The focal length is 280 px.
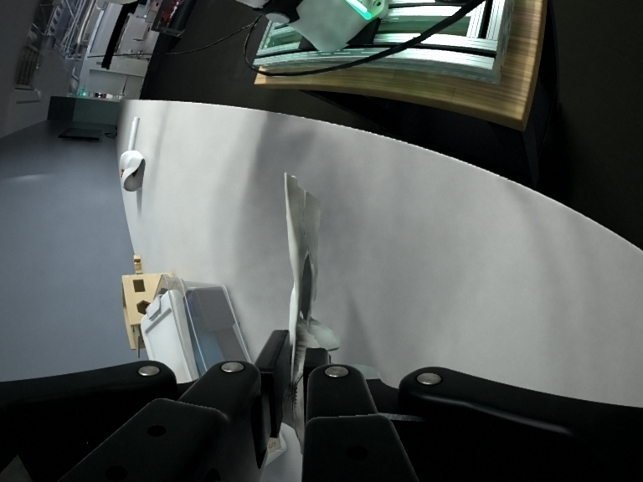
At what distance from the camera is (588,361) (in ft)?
0.356

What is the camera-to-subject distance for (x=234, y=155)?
15.85 inches

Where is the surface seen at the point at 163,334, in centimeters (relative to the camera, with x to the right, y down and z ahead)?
(-25.6, 15.1, 38.9)

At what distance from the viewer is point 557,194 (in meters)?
0.716

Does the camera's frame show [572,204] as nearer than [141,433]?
No

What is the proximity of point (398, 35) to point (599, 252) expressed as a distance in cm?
34.1

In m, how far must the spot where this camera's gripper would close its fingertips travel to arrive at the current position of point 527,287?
0.148

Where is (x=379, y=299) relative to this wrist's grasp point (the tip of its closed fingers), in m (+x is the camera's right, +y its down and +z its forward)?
(0.056, 0.007, 0.129)

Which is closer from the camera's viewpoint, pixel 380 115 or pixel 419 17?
pixel 419 17

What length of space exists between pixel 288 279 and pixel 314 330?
0.238 metres

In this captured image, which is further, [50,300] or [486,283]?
[50,300]

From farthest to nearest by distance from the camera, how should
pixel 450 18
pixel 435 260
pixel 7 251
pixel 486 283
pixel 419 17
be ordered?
pixel 7 251 → pixel 419 17 → pixel 435 260 → pixel 486 283 → pixel 450 18

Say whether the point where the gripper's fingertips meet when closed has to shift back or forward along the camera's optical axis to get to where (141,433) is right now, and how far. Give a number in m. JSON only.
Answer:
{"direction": "back", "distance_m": 0.075}

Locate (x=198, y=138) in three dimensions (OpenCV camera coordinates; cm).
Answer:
(-25.7, -21.5, 52.4)

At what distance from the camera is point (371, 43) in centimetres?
32.1

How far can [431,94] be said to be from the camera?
1.019 ft

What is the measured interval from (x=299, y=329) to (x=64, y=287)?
1297 mm

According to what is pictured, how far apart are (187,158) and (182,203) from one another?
4.14 inches

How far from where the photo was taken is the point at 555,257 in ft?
0.430

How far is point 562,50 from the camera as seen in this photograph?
602 mm

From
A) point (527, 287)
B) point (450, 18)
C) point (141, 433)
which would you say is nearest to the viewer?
point (141, 433)

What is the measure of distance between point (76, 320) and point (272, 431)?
3.645 feet

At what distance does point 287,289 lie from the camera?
1.028 ft

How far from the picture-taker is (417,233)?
0.203 meters

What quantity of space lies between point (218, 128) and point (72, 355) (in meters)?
0.839

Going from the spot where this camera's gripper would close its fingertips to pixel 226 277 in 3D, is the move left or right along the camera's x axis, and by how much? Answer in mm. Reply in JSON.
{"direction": "left", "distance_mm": 142}

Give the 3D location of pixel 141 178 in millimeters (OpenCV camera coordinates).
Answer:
(-816, -282, 1069)
